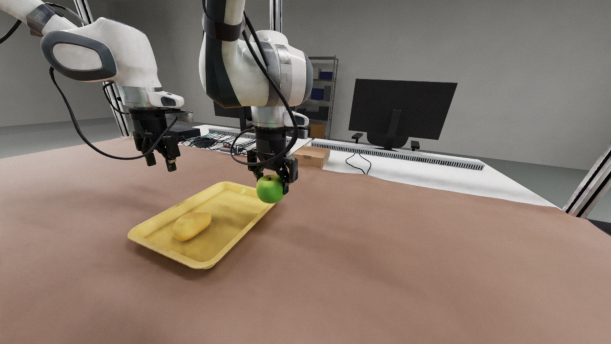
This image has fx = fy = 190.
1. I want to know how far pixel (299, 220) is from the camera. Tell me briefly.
It's 583 mm away.
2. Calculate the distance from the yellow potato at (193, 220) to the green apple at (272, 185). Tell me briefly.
218 mm or so.
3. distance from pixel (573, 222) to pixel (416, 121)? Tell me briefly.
Around 814 mm, point to point.
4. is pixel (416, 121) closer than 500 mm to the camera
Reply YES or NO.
NO
